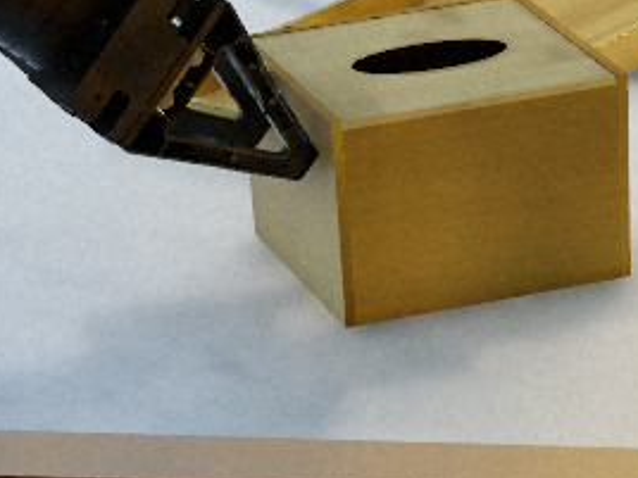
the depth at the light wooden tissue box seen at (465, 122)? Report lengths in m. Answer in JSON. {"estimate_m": 1.74}
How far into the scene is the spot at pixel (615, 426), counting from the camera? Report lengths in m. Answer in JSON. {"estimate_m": 1.65}
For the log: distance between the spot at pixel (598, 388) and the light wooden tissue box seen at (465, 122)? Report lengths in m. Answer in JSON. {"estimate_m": 0.12}
